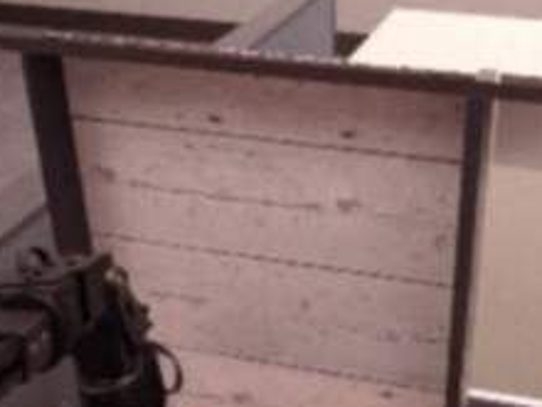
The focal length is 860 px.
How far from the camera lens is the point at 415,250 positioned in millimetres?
666

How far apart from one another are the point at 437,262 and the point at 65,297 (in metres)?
0.31

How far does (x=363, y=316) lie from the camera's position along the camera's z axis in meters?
0.71

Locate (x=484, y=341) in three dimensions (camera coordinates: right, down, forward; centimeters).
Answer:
(34.2, 22.1, 134.4)

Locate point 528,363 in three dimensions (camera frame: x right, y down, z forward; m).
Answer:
(0.412, 0.256, 1.333)

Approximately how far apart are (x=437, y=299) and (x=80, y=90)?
328mm

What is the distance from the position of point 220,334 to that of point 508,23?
958 millimetres

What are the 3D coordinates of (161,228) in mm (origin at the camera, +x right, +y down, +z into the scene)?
(-90, 21, 743)

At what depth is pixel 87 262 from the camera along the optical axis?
484 millimetres

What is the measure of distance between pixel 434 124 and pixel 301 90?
0.10m

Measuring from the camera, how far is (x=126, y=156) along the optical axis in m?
0.72

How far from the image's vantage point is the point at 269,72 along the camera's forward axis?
59.4cm

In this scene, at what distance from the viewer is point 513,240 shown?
125.0 cm

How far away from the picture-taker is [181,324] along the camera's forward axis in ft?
2.57

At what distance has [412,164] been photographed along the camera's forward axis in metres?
0.64

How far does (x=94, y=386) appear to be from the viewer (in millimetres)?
526
